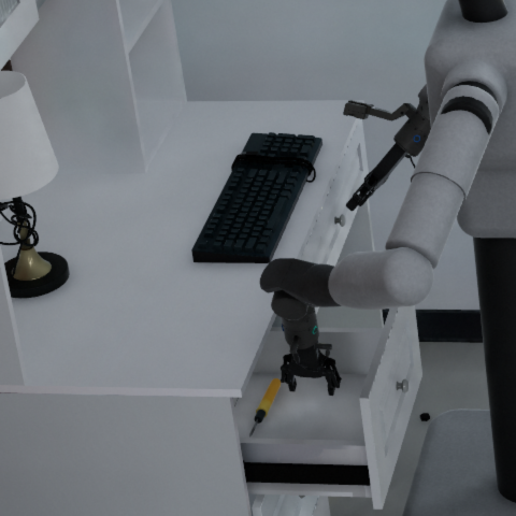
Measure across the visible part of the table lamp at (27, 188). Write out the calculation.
Real size ≈ 39.1 cm
Opposite edges: (16, 72), (38, 295)
Apparent size = √((38 − 16)² + (295 − 72)²) = 224 px
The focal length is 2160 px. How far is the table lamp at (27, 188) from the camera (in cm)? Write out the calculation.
Distance from the camera = focal length × real size ÷ apparent size = 2160 × 39.1 ÷ 224 = 377.0 cm
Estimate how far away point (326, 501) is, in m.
3.986
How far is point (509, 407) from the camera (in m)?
3.810
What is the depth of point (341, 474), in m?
3.489
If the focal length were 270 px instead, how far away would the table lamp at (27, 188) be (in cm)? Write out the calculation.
Distance from the camera = focal length × real size ÷ apparent size = 270 × 39.1 ÷ 224 = 47.1 cm
